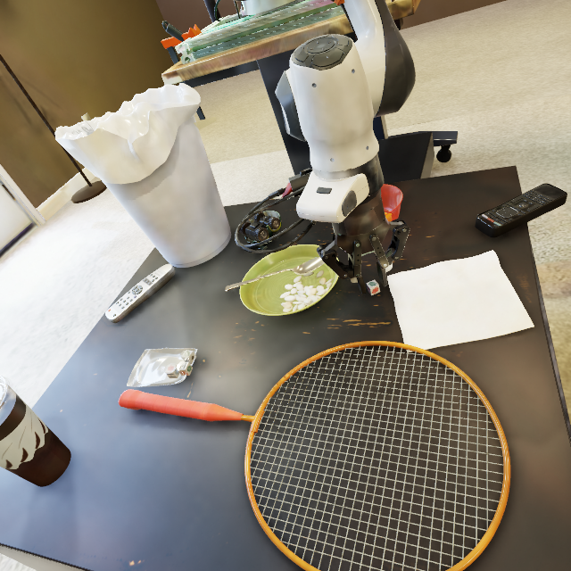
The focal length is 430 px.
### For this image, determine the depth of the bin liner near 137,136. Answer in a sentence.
I'd say 70.0 cm.

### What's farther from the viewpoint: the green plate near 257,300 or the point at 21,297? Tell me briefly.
The point at 21,297, I'd say.

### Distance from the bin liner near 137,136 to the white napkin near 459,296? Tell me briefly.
Estimated: 56.7 cm.

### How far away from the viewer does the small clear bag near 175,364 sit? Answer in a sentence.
I'd estimate 67.9 cm.

